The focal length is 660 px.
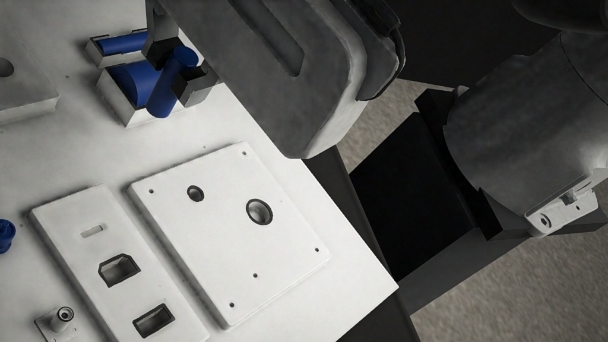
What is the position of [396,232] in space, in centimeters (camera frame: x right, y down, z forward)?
(10.0, 6.6, 70.9)

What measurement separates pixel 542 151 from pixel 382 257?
0.630 feet

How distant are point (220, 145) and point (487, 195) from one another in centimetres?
27.9

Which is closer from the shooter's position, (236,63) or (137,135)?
(236,63)

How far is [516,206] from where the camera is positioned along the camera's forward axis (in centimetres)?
64.0

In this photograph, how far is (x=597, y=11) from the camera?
9.54 inches

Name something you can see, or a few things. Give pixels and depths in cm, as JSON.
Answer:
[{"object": "thin blue cylinder", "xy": [111, 47], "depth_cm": 47.4}]

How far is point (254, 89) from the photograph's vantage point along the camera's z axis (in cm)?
33.1

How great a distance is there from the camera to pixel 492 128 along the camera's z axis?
62.7 centimetres

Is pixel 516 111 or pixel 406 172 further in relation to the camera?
pixel 406 172

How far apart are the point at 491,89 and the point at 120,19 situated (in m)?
0.36

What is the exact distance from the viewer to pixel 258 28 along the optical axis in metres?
0.32

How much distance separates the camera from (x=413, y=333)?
0.51m

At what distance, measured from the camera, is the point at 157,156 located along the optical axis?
459mm

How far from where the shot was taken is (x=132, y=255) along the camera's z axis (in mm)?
394

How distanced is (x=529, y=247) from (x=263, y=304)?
6.052 ft

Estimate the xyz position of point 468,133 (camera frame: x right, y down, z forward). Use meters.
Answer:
(0.160, -0.037, 0.645)

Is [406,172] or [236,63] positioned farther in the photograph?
[406,172]
